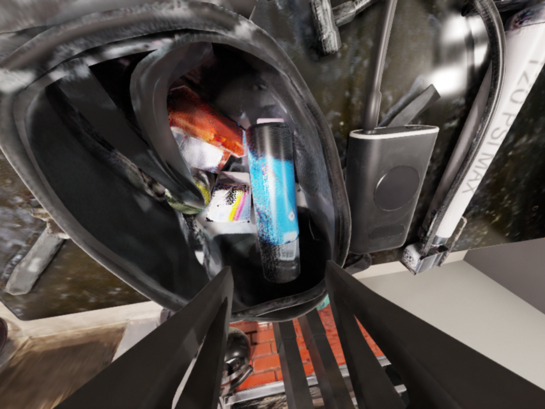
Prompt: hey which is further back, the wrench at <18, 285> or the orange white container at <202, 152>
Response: The wrench

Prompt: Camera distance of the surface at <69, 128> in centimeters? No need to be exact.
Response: 10 cm

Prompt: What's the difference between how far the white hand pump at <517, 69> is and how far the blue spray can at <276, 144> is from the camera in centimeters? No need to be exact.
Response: 3 cm

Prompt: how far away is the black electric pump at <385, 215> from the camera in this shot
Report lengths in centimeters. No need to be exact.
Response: 20 cm

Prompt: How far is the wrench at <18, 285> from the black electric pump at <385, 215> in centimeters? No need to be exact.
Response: 40 cm

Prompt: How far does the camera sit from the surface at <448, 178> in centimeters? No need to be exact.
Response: 22 cm

